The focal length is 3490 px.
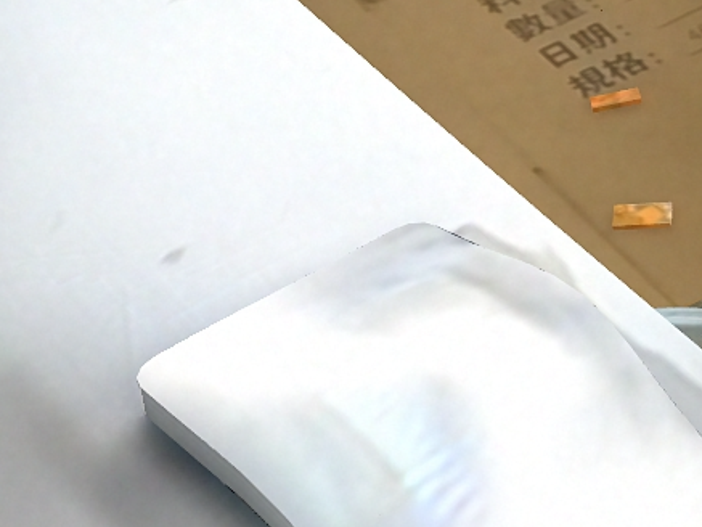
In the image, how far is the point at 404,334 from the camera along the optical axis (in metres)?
1.080

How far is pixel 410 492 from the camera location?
3.368 feet

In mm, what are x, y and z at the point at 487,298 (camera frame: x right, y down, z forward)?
(42, 11, 1082)

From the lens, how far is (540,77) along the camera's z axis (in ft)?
5.902

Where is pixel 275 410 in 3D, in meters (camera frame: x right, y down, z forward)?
(-0.023, 0.045, 1.070)

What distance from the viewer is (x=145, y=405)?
3.612 feet

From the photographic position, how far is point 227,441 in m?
1.065

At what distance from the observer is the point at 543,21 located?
1.835m

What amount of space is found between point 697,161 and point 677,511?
0.744 meters

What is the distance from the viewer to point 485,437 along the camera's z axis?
103.5cm

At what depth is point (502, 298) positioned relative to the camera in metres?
1.080

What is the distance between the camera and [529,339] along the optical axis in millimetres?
1061

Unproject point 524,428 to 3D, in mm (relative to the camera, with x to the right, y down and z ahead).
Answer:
(51, 49, 1034)
